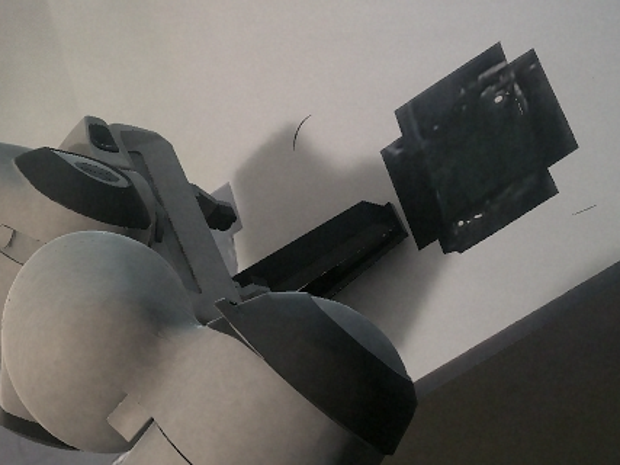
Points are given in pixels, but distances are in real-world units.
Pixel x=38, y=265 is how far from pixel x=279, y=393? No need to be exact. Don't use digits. twenty centimetres
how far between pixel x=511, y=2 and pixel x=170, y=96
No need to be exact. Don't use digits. thirty-four centimetres
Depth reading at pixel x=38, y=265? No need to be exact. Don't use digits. one hundred thirty-three centimetres
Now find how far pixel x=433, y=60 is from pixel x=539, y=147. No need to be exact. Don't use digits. fourteen centimetres
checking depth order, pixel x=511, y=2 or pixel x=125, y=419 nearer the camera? pixel x=125, y=419
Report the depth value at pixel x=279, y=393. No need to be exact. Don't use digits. one hundred twenty centimetres
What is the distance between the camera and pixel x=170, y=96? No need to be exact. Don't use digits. two hundred three centimetres
